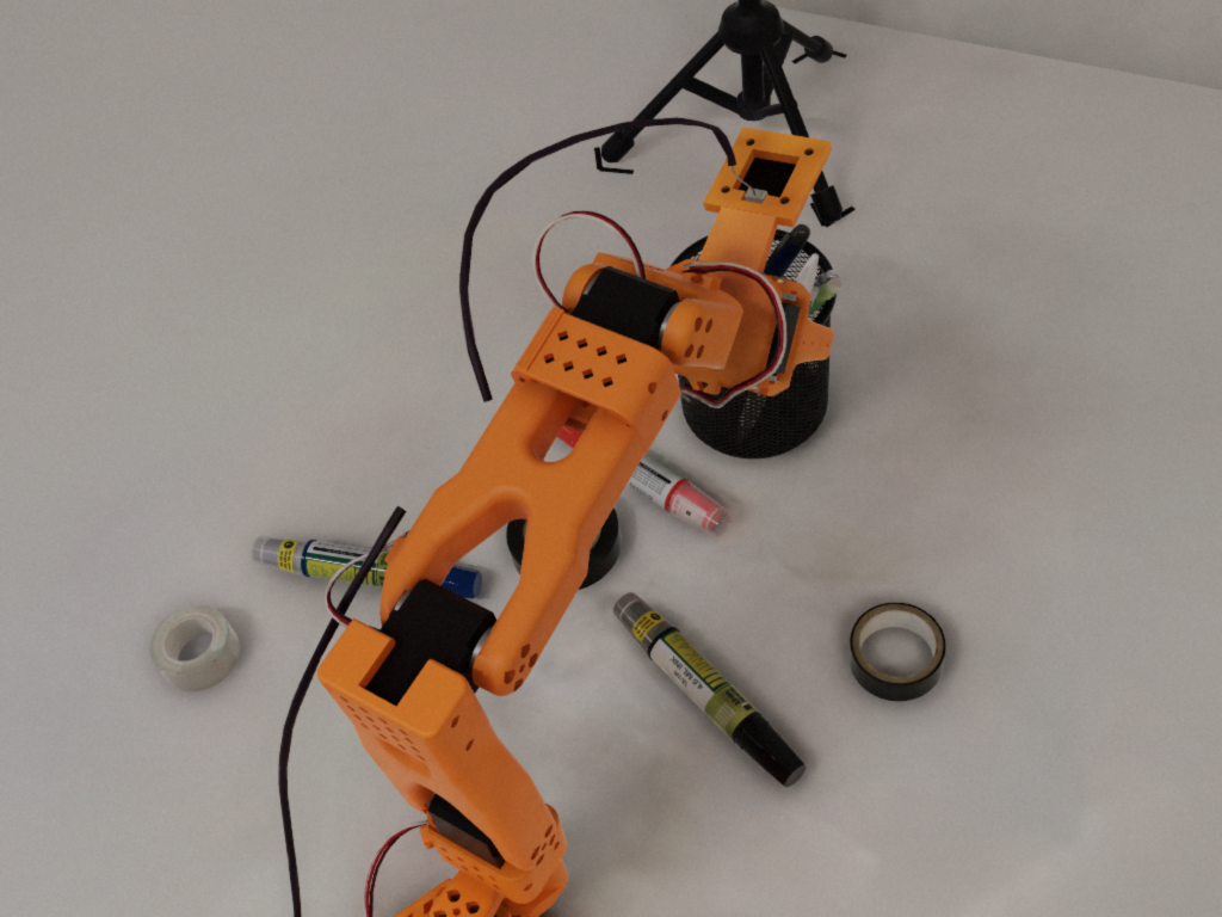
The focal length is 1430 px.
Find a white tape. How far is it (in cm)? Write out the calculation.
Location: (177, 676)
Opposite edges: (171, 613), (218, 683)
Apparent size = sqrt((218 - 171)**2 + (683 - 613)**2) = 84 px
Real size ~ 4.6 cm
Distance from the camera = focal length * real size / apparent size = 1430 * 4.6 / 84 = 78.3 cm
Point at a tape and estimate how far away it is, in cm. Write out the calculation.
Location: (896, 616)
Opposite edges: (898, 601), (898, 700)
Apparent size = 700 - 601 = 99 px
Real size ~ 5.0 cm
Distance from the camera = focal length * real size / apparent size = 1430 * 5.0 / 99 = 72.2 cm
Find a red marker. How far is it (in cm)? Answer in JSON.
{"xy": [654, 486], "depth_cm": 78.7}
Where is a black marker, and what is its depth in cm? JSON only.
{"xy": [728, 697], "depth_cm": 70.4}
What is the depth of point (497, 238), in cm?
94.2
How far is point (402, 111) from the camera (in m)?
1.03
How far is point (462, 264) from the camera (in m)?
0.56
